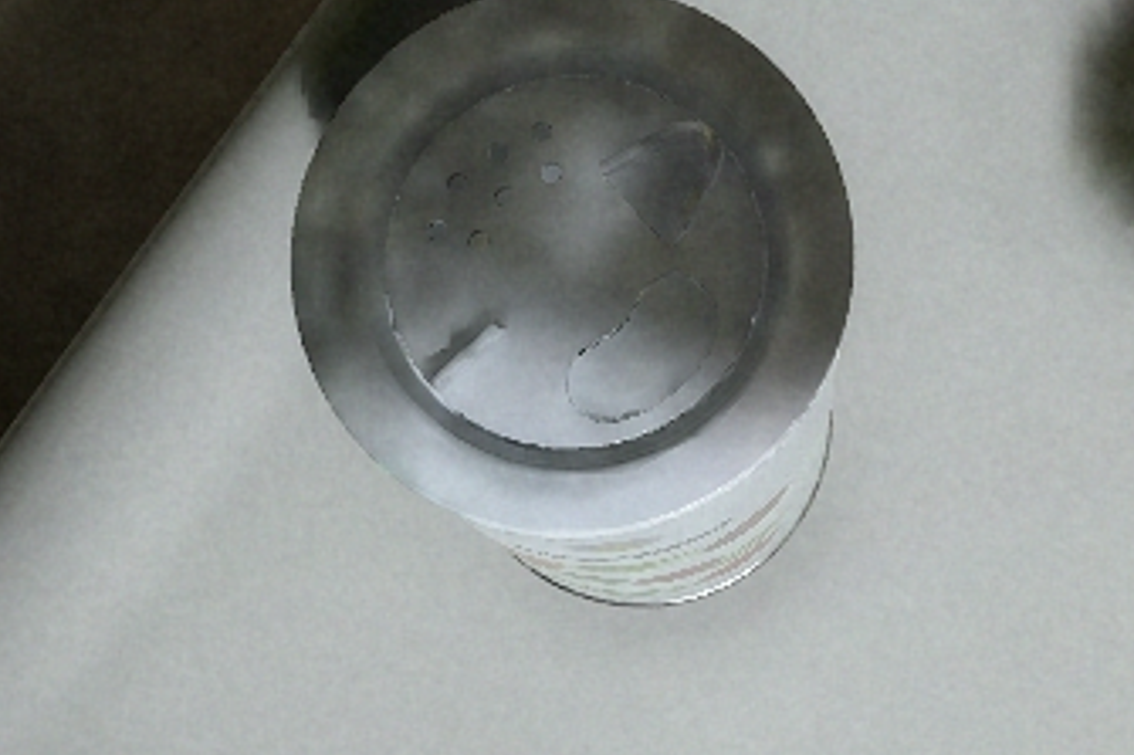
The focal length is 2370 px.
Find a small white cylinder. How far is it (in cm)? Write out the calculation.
Position in the image: (638, 333)
Edges: (438, 507), (754, 45)
Span in pixels = sqrt((754 - 438)**2 + (507 - 45)**2) = 560 px
Physical span ~ 4.0 cm
Depth = focal length * physical span / span in pixels = 2370 * 4.0 / 560 = 16.9 cm
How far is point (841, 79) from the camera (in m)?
0.27
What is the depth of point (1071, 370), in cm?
26.1
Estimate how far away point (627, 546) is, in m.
0.18
